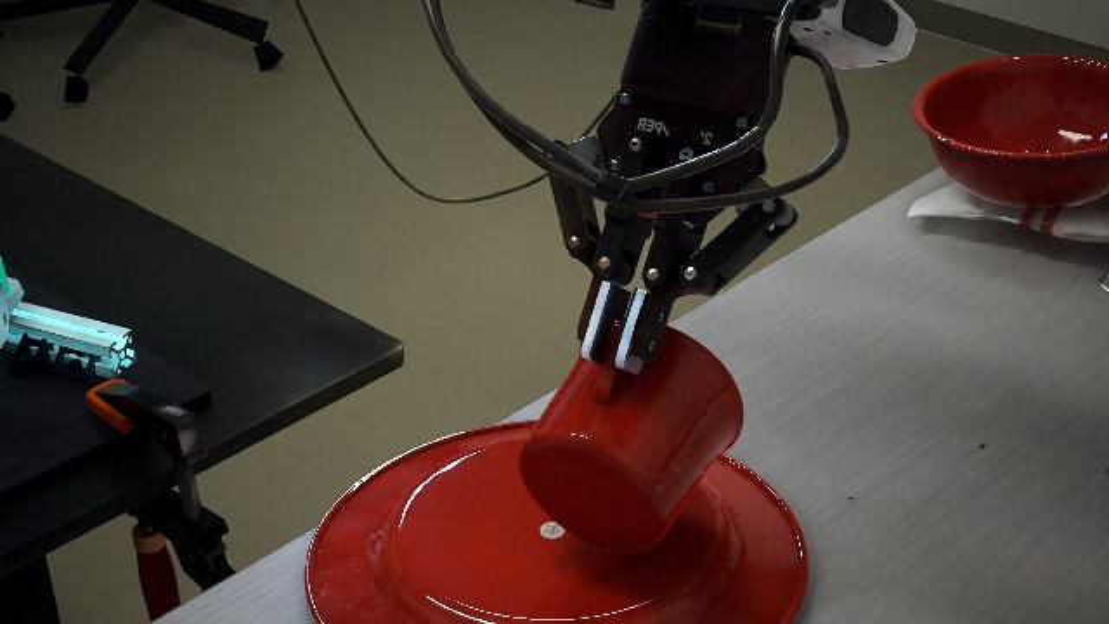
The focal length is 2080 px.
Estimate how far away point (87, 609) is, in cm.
254.3
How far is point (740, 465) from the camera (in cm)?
113.2
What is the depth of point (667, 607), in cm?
99.8
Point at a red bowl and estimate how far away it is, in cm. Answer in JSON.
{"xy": [1030, 101], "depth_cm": 144.9}
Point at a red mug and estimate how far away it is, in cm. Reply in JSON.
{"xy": [591, 439], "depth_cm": 96.9}
